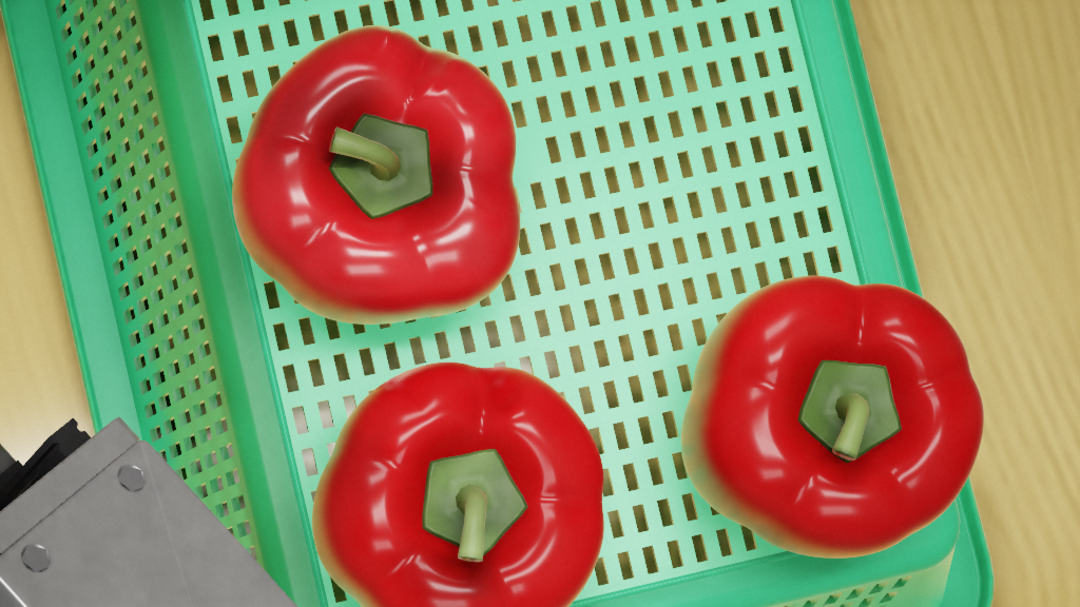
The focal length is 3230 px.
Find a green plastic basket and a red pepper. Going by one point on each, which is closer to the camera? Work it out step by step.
Green plastic basket: pixel (840, 102), depth ≈ 91.5 cm
Red pepper: pixel (441, 462), depth ≈ 80.8 cm
Compare the depths: 80.8 < 91.5
Closer to the camera: red pepper
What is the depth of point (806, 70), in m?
0.915
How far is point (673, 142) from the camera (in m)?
0.906
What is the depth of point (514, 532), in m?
0.811
